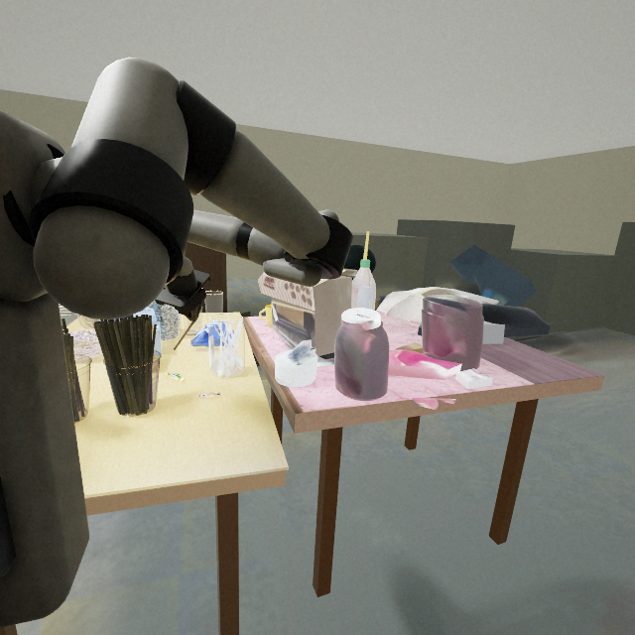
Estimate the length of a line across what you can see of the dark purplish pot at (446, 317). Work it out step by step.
Actual span ≈ 20.3 cm
Edges: (452, 295), (452, 362)
Apparent span = 362 − 295 = 67 px
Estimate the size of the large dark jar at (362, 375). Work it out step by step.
Actual span ≈ 17.1 cm
Edges: (362, 330), (362, 400)
Apparent span = 400 − 330 = 70 px
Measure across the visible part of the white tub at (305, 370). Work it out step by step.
Actual span ≈ 11.0 cm
Edges: (275, 366), (316, 371)
Apparent span = √((316 − 275)² + (371 − 366)²) = 41 px
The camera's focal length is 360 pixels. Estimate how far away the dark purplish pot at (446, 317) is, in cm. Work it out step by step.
Distance from the camera = focal length × actual span / apparent span = 360 × 20.3 / 67 = 109.1 cm
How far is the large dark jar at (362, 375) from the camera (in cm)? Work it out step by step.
Distance from the camera = focal length × actual span / apparent span = 360 × 17.1 / 70 = 87.9 cm
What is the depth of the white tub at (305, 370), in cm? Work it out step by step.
Distance from the camera = focal length × actual span / apparent span = 360 × 11.0 / 41 = 96.6 cm
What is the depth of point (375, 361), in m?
0.857
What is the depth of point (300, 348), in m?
0.990
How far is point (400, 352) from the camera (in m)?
1.088
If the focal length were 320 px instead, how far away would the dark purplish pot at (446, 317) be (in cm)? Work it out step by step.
Distance from the camera = focal length × actual span / apparent span = 320 × 20.3 / 67 = 97.0 cm
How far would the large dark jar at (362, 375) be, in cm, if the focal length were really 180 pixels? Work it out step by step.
Distance from the camera = focal length × actual span / apparent span = 180 × 17.1 / 70 = 44.0 cm
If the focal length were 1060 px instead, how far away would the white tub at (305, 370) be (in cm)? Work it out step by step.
Distance from the camera = focal length × actual span / apparent span = 1060 × 11.0 / 41 = 284.4 cm
